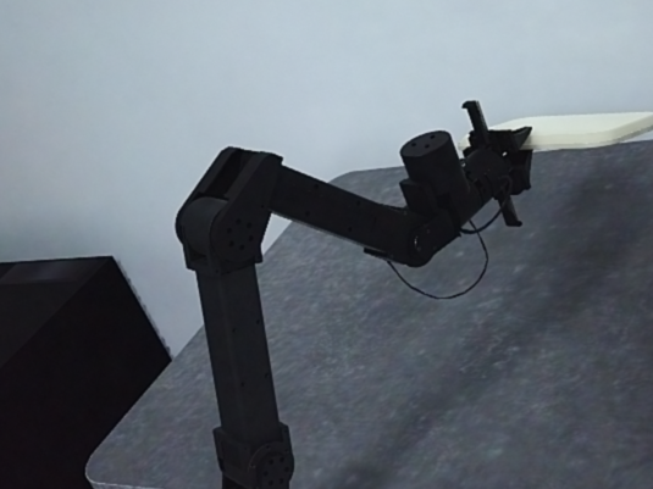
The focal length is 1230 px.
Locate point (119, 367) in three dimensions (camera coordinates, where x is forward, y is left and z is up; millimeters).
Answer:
(2666, 451, -267)

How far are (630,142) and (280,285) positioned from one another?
582 mm

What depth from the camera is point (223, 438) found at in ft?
4.336

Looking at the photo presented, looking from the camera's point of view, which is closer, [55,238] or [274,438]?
[274,438]

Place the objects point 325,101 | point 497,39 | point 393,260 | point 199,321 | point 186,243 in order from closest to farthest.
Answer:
1. point 186,243
2. point 393,260
3. point 497,39
4. point 325,101
5. point 199,321

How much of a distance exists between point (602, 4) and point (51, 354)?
1354 millimetres

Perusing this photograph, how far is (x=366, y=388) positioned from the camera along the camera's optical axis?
5.240ft

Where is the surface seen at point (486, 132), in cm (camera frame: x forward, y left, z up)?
(148.1, -19.3, 13.5)

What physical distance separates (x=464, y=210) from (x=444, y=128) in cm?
62.6

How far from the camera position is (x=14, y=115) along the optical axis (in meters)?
2.561

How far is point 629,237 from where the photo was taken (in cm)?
164.9

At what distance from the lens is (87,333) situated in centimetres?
259.9

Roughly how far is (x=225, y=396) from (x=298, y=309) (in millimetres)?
550

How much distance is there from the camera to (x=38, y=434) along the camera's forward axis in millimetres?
2484

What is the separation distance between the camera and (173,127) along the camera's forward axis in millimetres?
2345

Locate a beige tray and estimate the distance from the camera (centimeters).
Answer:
(631, 127), 149.8 centimeters

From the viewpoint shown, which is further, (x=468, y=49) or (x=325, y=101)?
(x=325, y=101)

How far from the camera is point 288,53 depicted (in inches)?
82.35
